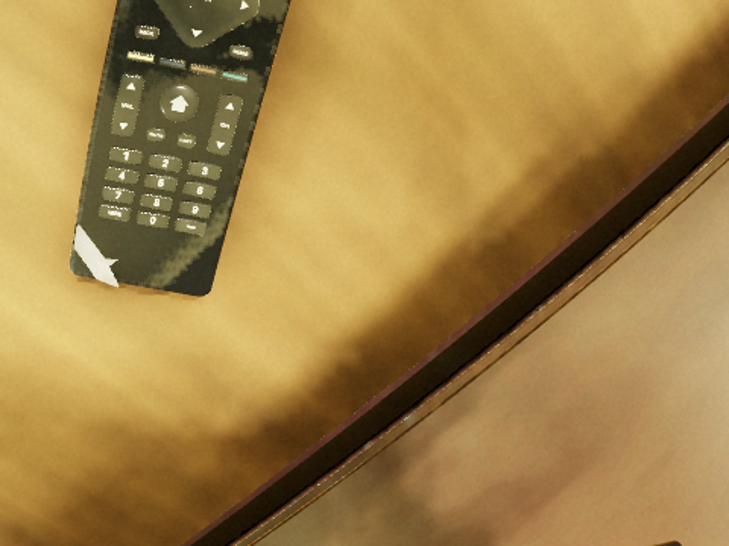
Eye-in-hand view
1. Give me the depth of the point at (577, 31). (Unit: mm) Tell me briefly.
271mm or so.
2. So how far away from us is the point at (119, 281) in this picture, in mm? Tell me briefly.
Estimated at 241mm.
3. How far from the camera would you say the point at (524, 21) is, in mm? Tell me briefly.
Somewhere near 264mm.
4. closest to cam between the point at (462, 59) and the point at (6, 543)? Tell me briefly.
the point at (462, 59)
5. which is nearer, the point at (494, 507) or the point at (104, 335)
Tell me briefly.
The nearer one is the point at (494, 507).
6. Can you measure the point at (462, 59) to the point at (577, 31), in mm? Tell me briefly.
I'd say 56mm.
